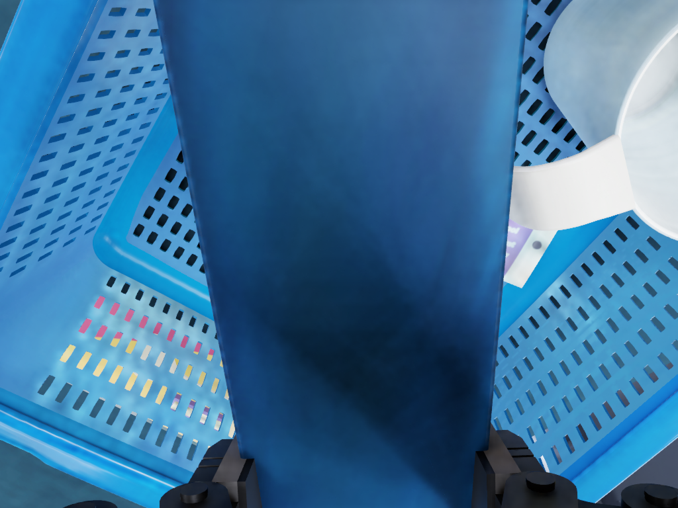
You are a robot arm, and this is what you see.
How far back from the lens is the blue basket at <87, 231> (millimetres)? Answer in a sentence. -> I'd estimate 289mm.
In this image, which is closer: point <359, 110> or point <503, 453>? Answer in a sentence. -> The closer one is point <359, 110>.
Please report the distance between the lens and point <584, 405>. Use millimetres. Tell me briefly. -> Maybe 271mm.
Report the depth value at point <233, 116>. Use millimetres. Tell me briefly. -> 95mm from the camera.
